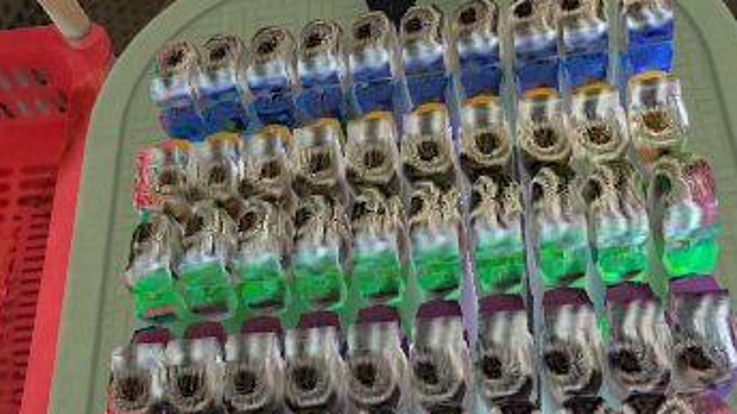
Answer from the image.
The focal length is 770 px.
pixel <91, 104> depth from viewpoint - 62.4 cm
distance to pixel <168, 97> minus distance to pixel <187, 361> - 3.8 cm
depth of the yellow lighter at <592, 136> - 16.2 cm
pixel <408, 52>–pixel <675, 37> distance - 29.7 cm
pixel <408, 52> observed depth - 18.3 cm
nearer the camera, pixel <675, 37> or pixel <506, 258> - Pixel <506, 258>
